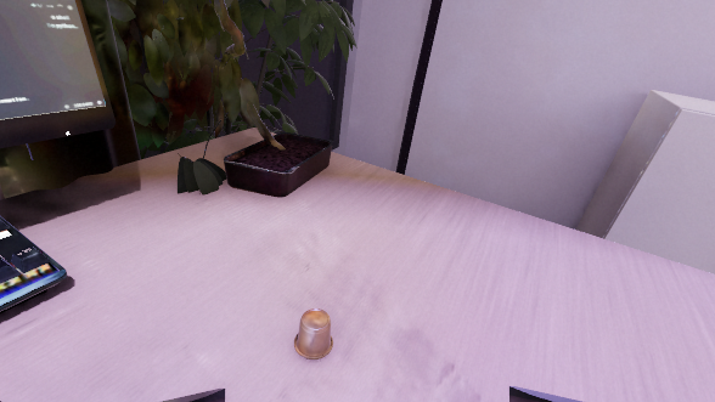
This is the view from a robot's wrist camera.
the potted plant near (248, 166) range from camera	45.8 cm
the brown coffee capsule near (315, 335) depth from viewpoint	24.9 cm
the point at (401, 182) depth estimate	57.0 cm
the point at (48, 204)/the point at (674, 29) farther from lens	The point at (674, 29)
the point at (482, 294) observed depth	35.1 cm
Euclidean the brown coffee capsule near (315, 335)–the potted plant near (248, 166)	27.4 cm
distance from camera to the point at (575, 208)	163.1 cm
